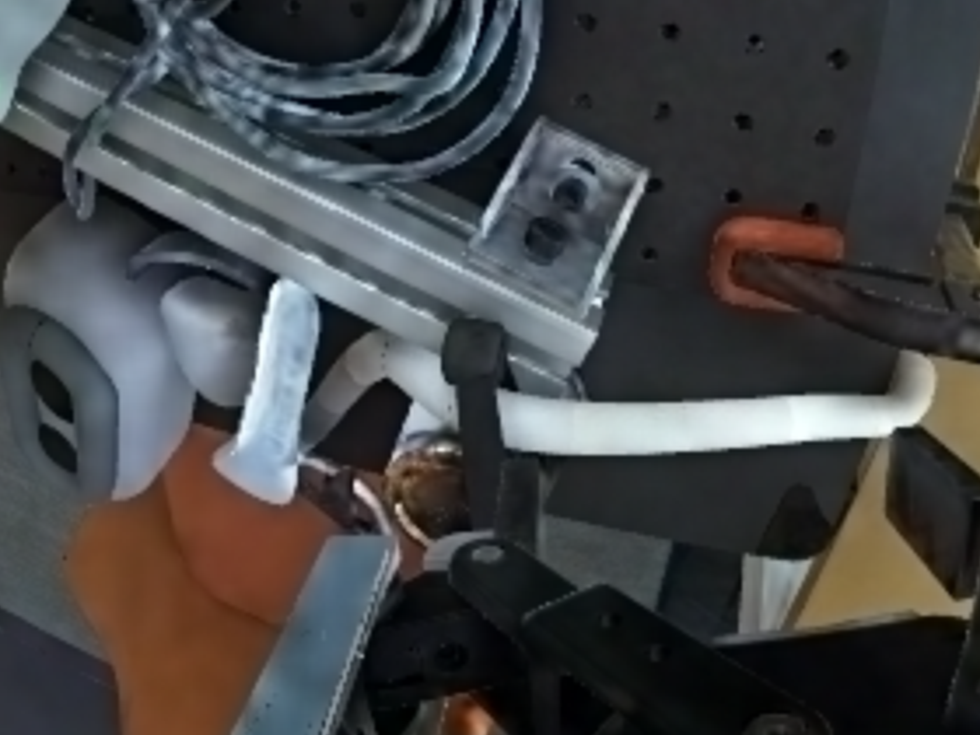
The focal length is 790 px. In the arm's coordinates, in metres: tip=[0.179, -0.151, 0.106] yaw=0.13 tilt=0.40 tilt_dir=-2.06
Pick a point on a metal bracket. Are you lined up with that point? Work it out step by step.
Metal bracket: pixel (558, 194)
Going straight down, the gripper lands at: (729, 264)
Offset right in the image ~ -0.053 m
Offset up in the image ~ 0.023 m
Image right, in the arm's axes = (cos(yaw), sin(yaw)) = (cos(0.13), sin(0.13)) = (0.992, 0.130)
Image up, in the arm's axes = (-sin(yaw), cos(yaw)) = (-0.130, 0.992)
Move = offset right * image right + offset up * image up = -0.053 * (0.992, 0.130) + 0.023 * (-0.130, 0.992) = (-0.056, 0.016) m
Goal = tip + move = (0.179, -0.151) + (-0.056, 0.016) = (0.123, -0.135) m
Distance to move = sqrt((-0.056)**2 + 0.016**2) = 0.058 m
Lined up (within 0.02 m)? 0.058 >= 0.02, so no
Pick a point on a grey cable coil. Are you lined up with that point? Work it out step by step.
Grey cable coil: pixel (201, 71)
Going straight down, the gripper lands at: (729, 264)
Offset right in the image ~ -0.167 m
Offset up in the image ~ 0.071 m
Image right, in the arm's axes = (cos(yaw), sin(yaw)) = (cos(0.13), sin(0.13)) = (0.992, 0.130)
Image up, in the arm's axes = (-sin(yaw), cos(yaw)) = (-0.130, 0.992)
Move = offset right * image right + offset up * image up = -0.167 * (0.992, 0.130) + 0.071 * (-0.130, 0.992) = (-0.175, 0.049) m
Goal = tip + move = (0.179, -0.151) + (-0.175, 0.049) = (0.004, -0.102) m
Distance to move = sqrt((-0.175)**2 + 0.049**2) = 0.182 m
Lined up (within 0.02 m)? 0.182 >= 0.02, so no
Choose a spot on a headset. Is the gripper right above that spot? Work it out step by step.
Headset: pixel (106, 320)
Going straight down, the gripper lands at: (729, 264)
Offset right in the image ~ -0.228 m
Offset up in the image ~ -0.017 m
Image right, in the arm's axes = (cos(yaw), sin(yaw)) = (cos(0.13), sin(0.13)) = (0.992, 0.130)
Image up, in the arm's axes = (-sin(yaw), cos(yaw)) = (-0.130, 0.992)
Move = offset right * image right + offset up * image up = -0.228 * (0.992, 0.130) + (-0.017) * (-0.130, 0.992) = (-0.224, -0.047) m
Goal = tip + move = (0.179, -0.151) + (-0.224, -0.047) = (-0.045, -0.198) m
Distance to move = sqrt((-0.224)**2 + (-0.047)**2) = 0.229 m
Lined up (within 0.02 m)? 0.229 >= 0.02, so no
